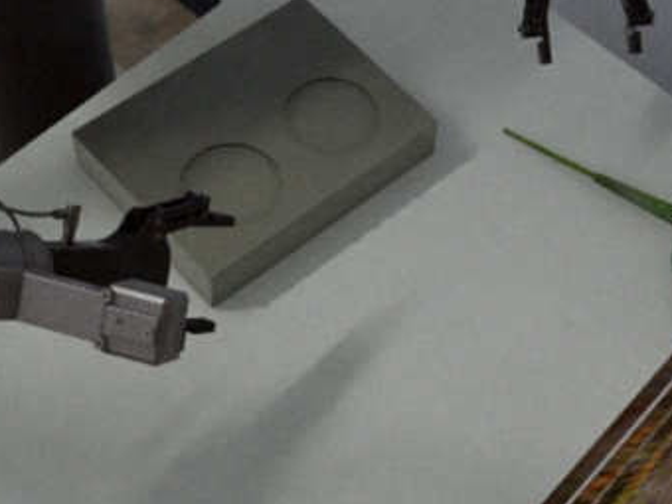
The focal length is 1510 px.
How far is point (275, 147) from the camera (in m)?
1.250
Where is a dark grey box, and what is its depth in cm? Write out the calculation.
Position in the image: (269, 165)
Endpoints: (197, 57), (321, 232)
Size in pixels = sqrt((321 - 197)^2 + (232 - 57)^2) = 214 px
Real size ≈ 18.8 cm
Distance from the camera = focal length * real size / size in pixels = 1510 * 18.8 / 214 = 132.7 cm
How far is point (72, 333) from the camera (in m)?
0.902
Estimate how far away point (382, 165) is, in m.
1.265
